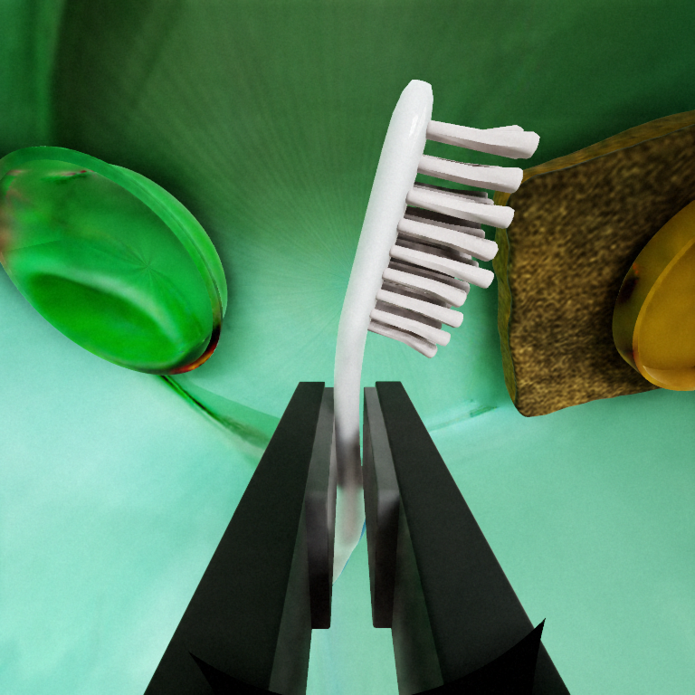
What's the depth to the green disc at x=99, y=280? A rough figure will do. 15 centimetres.
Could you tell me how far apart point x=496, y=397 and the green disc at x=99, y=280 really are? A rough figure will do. 23 centimetres.
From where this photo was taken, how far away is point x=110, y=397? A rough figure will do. 18 centimetres.
